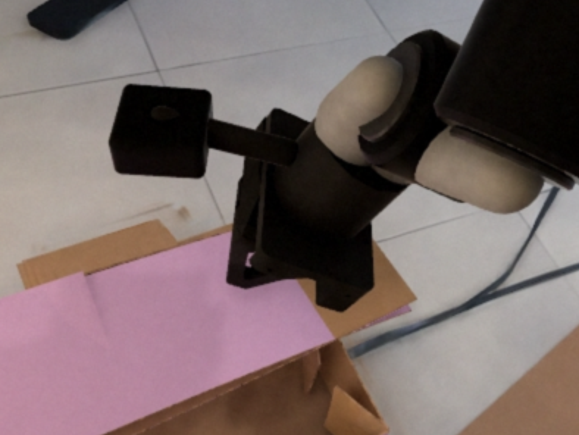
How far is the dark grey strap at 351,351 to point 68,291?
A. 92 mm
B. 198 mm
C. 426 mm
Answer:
C
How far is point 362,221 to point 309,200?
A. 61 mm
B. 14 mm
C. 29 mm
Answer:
C
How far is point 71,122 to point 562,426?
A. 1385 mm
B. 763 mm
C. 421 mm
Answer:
B
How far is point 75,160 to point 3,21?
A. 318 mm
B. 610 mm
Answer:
A
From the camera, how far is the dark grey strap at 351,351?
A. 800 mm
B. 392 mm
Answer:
A
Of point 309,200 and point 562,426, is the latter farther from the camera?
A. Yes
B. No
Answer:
A
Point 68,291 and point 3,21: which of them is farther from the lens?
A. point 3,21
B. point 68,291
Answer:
A
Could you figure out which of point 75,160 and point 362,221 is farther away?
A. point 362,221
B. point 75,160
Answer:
B
